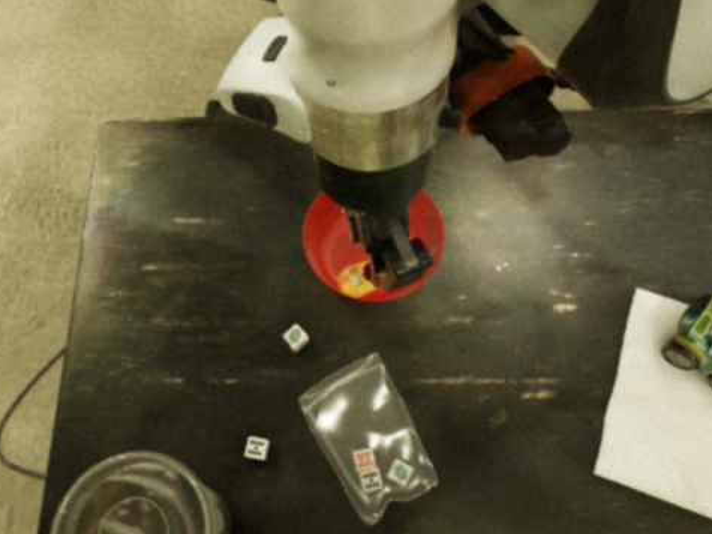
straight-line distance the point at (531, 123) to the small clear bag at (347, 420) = 273 millimeters
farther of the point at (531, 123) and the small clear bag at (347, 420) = the small clear bag at (347, 420)
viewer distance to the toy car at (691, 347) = 498 millimeters
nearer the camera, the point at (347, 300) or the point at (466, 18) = the point at (466, 18)
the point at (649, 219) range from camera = 574 millimeters
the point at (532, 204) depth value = 577 millimeters
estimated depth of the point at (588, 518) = 485 millimeters
